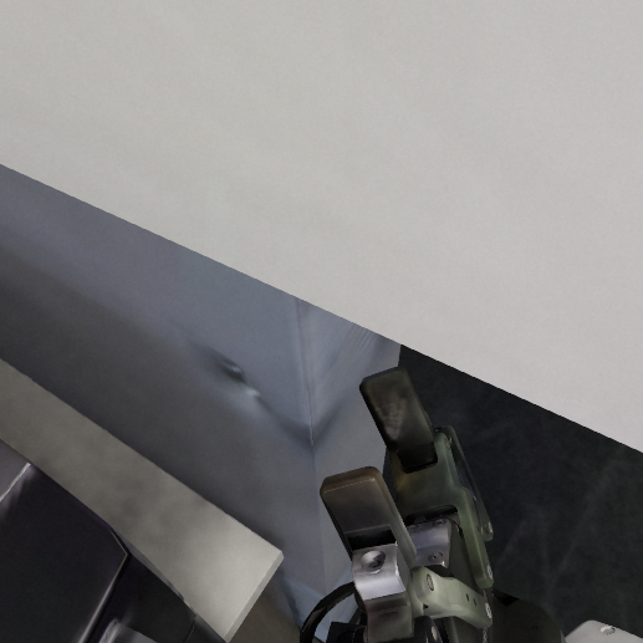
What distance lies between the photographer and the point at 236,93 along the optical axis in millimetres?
205

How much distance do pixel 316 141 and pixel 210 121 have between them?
35 mm

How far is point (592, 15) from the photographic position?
0.141m

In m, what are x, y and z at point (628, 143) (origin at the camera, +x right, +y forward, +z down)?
(0.059, 0.160, -0.035)

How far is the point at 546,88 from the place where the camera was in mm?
158

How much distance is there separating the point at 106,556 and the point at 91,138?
9.19 inches

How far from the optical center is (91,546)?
404mm

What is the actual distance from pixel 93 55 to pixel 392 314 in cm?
12.2

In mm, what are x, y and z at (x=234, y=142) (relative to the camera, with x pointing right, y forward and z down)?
(-25, 224, -51)

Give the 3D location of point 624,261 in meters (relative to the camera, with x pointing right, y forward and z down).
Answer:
(0.068, 0.189, -0.014)

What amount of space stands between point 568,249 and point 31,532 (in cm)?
32.5

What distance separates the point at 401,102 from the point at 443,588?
18.7 centimetres

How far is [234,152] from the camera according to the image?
0.748 feet

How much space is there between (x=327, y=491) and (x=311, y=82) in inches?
5.79

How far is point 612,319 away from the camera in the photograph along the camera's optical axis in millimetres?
209

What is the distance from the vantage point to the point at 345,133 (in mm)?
198

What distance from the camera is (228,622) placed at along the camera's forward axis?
805mm

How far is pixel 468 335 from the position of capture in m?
0.250
